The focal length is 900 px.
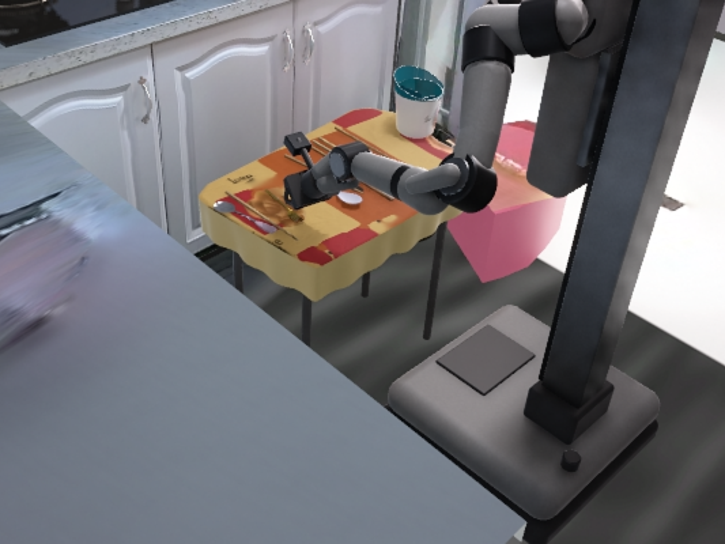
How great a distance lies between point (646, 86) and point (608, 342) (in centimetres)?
57.5

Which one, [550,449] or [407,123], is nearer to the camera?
[550,449]

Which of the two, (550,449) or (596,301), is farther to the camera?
(550,449)

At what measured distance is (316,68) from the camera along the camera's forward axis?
249.1 cm

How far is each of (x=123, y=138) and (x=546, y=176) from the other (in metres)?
1.021

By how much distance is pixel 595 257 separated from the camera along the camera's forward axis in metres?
1.694

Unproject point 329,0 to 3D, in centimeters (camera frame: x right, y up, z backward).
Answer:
(-8.7, 72.6, -240.3)

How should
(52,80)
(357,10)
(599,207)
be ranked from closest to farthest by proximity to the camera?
(599,207), (52,80), (357,10)

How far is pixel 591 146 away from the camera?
1594mm

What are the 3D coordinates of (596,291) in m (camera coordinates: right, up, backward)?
(0.453, -0.038, -1.726)

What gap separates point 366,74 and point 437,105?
564mm

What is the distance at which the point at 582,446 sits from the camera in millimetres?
1926

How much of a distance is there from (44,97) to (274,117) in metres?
0.699

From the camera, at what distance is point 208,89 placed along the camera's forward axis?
224.0cm

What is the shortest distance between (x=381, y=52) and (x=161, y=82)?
78.4 centimetres

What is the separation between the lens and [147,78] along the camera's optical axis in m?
2.088

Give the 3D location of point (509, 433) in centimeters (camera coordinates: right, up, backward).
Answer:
(32.0, -35.1, -194.6)

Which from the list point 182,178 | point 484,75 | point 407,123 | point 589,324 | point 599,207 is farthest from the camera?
point 182,178

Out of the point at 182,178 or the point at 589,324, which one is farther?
the point at 182,178

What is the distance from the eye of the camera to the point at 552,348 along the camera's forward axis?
1876mm

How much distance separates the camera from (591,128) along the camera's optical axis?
5.151 feet

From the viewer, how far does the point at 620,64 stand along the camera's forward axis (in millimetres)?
1496

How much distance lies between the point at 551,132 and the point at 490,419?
2.255ft
